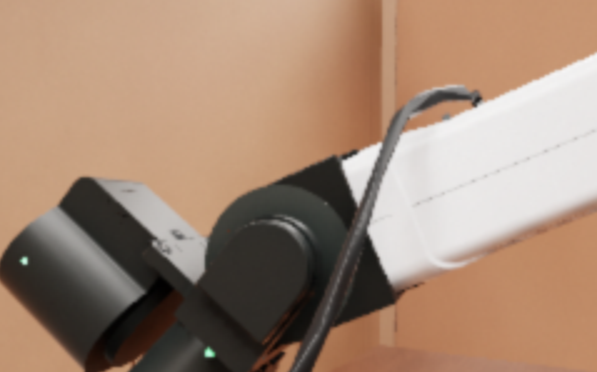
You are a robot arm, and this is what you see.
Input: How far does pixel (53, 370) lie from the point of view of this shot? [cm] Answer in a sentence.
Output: The camera sees pixel (53, 370) at a depth of 41.1 cm.
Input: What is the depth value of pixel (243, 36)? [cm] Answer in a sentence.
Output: From the viewpoint of this photo, pixel (243, 36) is 60.4 cm away.
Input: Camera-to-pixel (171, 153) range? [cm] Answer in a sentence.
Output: From the viewpoint of this photo, pixel (171, 153) is 51.0 cm away.
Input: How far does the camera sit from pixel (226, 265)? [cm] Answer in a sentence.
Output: Pixel (226, 265) appears at a camera distance of 18.6 cm.
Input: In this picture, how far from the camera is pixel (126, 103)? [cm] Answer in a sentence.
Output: Pixel (126, 103) lies at roughly 46.9 cm from the camera.
